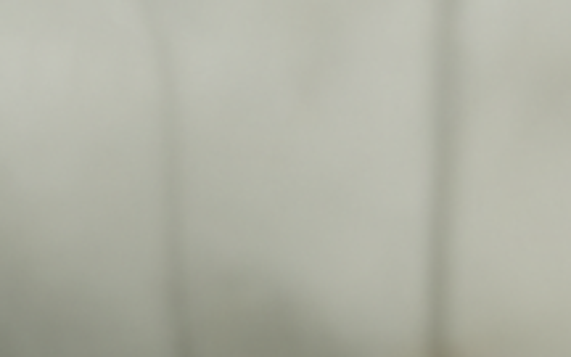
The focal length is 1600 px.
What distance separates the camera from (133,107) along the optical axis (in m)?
0.118

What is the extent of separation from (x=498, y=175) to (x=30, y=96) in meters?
0.036

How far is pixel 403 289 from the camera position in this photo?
119 mm

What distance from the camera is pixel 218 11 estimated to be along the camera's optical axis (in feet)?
0.362

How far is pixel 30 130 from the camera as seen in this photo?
122mm

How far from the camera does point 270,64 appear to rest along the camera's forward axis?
0.111 meters

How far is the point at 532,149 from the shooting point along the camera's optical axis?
0.111 m

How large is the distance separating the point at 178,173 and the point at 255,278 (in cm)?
1.1

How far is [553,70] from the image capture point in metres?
0.106

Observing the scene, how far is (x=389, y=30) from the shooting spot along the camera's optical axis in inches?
4.27

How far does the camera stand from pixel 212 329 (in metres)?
0.127

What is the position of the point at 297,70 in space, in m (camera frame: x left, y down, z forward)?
(-0.001, -0.008, 0.111)

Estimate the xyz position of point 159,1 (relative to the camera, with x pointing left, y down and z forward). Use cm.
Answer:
(0.9, -1.2, 11.1)

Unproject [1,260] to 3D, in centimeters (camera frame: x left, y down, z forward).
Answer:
(2.3, 0.7, 12.9)
